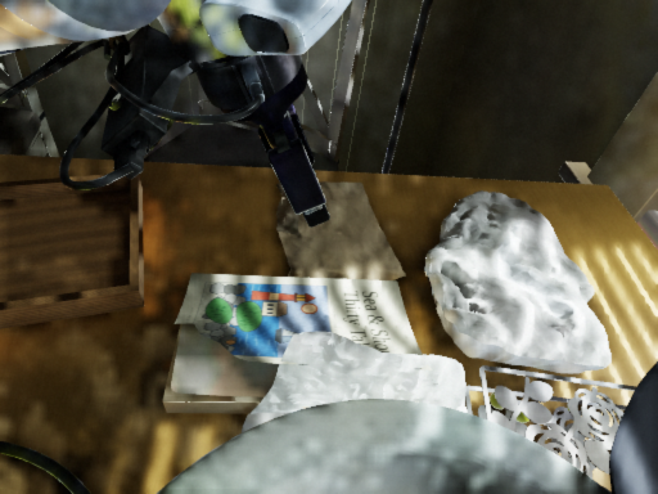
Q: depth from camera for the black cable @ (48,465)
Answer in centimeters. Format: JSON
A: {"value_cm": 30.8}
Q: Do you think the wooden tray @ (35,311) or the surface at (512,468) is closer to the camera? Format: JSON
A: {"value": "surface at (512,468)"}
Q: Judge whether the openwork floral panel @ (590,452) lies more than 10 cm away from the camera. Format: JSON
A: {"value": true}
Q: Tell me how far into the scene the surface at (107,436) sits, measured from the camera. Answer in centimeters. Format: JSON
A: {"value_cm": 33.2}
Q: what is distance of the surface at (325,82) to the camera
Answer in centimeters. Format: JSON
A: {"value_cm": 124.5}
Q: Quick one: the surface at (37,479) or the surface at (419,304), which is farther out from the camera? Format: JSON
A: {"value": "surface at (419,304)"}
